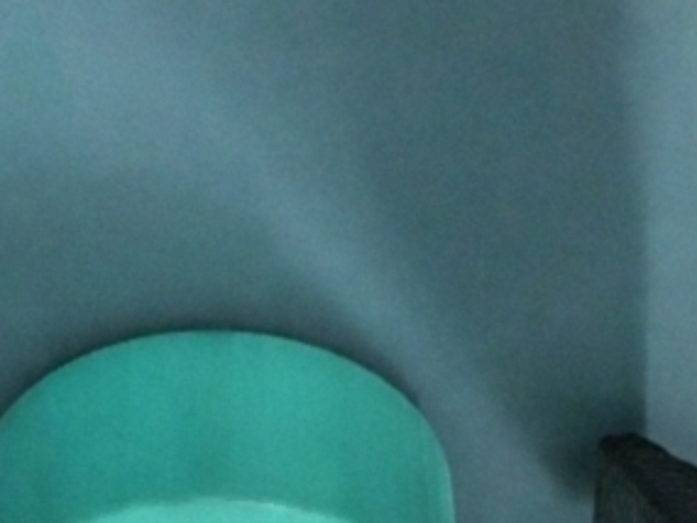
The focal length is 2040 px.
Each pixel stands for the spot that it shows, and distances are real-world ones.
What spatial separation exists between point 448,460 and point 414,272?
0.024 meters

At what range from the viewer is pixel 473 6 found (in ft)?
0.503

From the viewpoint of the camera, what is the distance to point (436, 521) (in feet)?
0.564

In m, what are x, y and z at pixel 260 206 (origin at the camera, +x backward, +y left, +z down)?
(-0.166, 0.007, -0.004)

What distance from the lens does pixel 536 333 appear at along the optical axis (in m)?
0.177

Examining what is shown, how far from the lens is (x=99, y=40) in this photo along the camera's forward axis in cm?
15.4

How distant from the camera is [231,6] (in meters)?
0.152

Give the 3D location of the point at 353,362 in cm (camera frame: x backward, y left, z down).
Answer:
(-17.5, 0.0, 0.9)

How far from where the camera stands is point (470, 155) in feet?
0.535

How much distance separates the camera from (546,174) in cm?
16.5

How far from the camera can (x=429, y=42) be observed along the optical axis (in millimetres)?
155

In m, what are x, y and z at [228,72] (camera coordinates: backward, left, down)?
(-0.156, 0.009, -0.015)

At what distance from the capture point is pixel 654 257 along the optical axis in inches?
6.75
